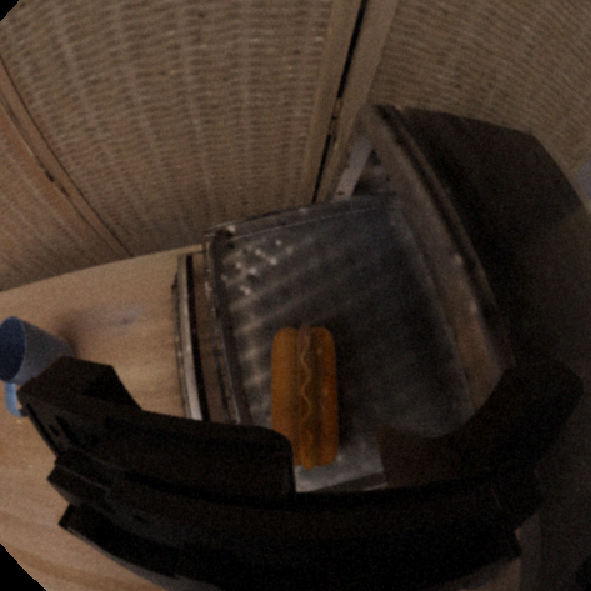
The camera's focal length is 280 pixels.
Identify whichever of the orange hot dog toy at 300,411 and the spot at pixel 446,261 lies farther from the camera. Probably the orange hot dog toy at 300,411.
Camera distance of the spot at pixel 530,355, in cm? About 11.1 cm from the camera.
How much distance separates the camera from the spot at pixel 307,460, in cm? 16.5 cm, roughly.
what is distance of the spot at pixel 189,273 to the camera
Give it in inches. It's 12.2 in away.
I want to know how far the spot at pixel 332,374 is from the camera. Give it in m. 0.192 m from the camera.
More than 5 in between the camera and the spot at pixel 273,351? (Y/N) Y.
